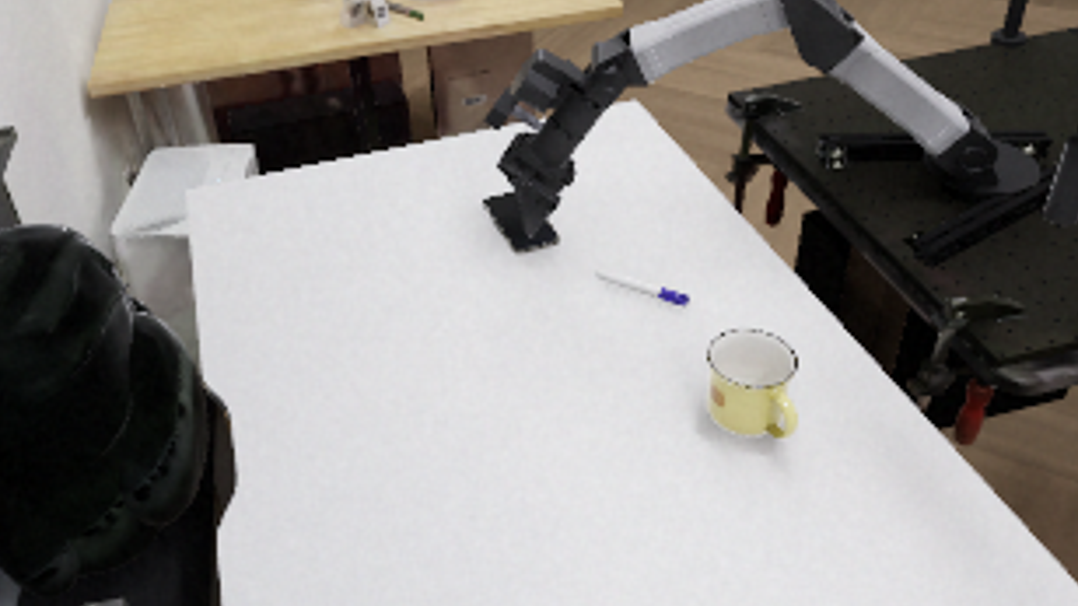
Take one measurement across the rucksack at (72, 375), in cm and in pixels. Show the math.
Actual size ≈ 46.4 cm
Edge pixels: (36, 224), (119, 567)
Size in pixels = √((119 - 36)² + (567 - 224)²) = 353 px
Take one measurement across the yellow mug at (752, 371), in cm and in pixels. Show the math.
Actual size ≈ 11.8 cm
Edge pixels: (752, 329), (752, 433)
Size in pixels = 433 - 329 = 104 px
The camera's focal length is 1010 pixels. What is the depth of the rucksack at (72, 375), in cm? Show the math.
Depth = focal length × actual size / size in pixels = 1010 × 46.4 / 353 = 132.8 cm
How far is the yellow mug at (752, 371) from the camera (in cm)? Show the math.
Depth = focal length × actual size / size in pixels = 1010 × 11.8 / 104 = 114.6 cm
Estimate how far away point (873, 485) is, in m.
1.067
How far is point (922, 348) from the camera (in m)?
1.632
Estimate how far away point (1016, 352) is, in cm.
110.2
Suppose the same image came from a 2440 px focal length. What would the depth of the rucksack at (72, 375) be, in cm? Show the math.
Depth = focal length × actual size / size in pixels = 2440 × 46.4 / 353 = 320.7 cm
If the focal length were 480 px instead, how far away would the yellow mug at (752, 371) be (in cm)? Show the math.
Depth = focal length × actual size / size in pixels = 480 × 11.8 / 104 = 54.5 cm
